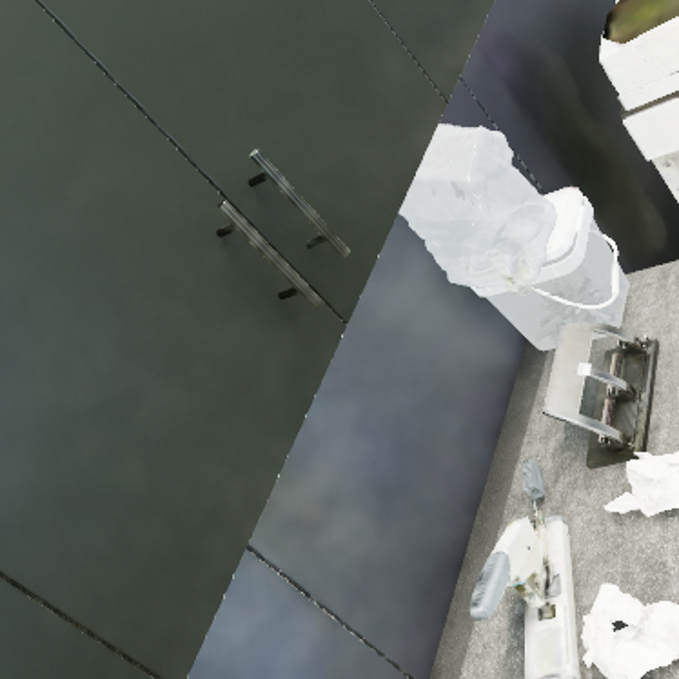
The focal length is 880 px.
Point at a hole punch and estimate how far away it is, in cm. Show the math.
Position in the image: (621, 373)
Edge pixels: (590, 469), (608, 325)
Size in the image = √((608 − 590)² + (469 − 325)²) = 145 px
True size ≈ 26.5 cm
Depth = focal length × true size / size in the image = 880 × 26.5 / 145 = 160.8 cm
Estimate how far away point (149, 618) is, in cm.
75.3
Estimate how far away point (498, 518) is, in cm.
158.4
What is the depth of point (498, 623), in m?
1.428
